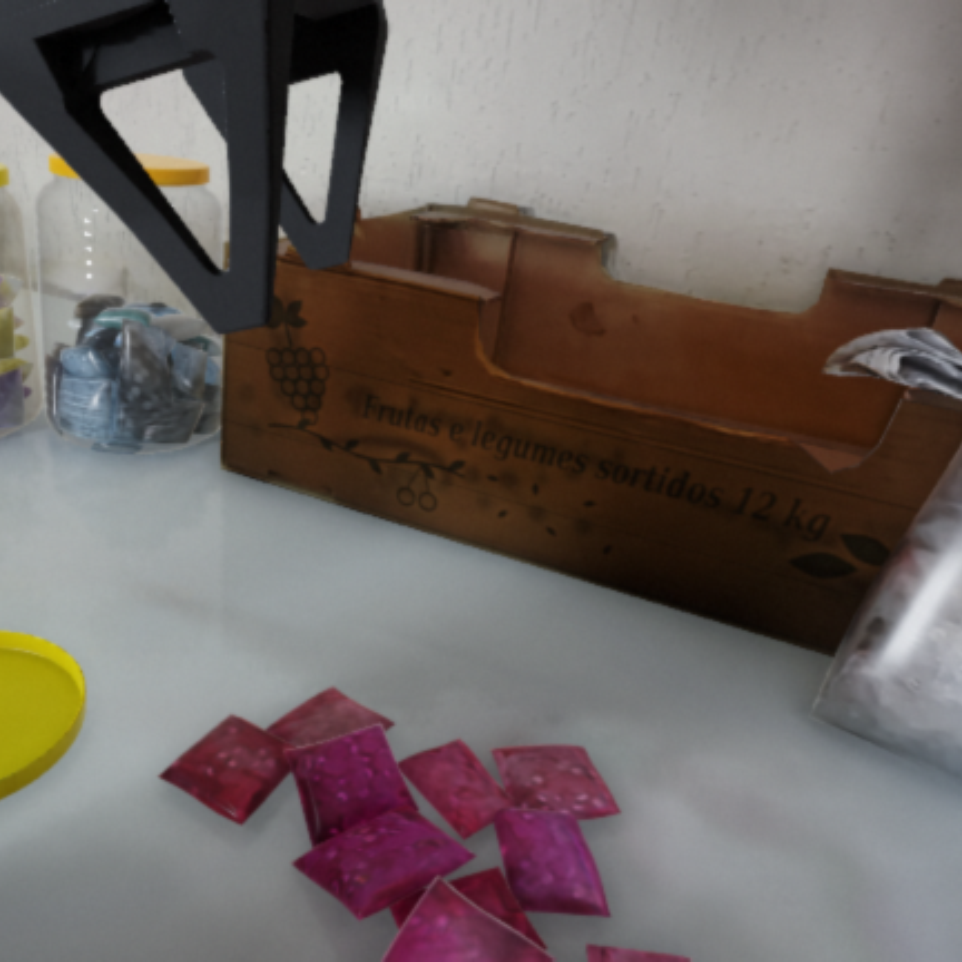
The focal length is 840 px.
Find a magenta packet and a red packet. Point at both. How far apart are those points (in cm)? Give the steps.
Magenta packet: at (355, 878), depth ≈ 30.0 cm
Red packet: at (477, 805), depth ≈ 34.4 cm
Gap across the image ≈ 5.0 cm
Depth gap = 34.4 − 30.0 = 4.4 cm
Total distance = √(gap across the image² + depth gap²) = √(5.0² + 4.4²) = 6.7 cm
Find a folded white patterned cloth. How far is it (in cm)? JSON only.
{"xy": [931, 370], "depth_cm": 41.0}
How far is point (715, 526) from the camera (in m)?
0.49
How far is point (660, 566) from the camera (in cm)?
51.1
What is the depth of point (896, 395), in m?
0.77
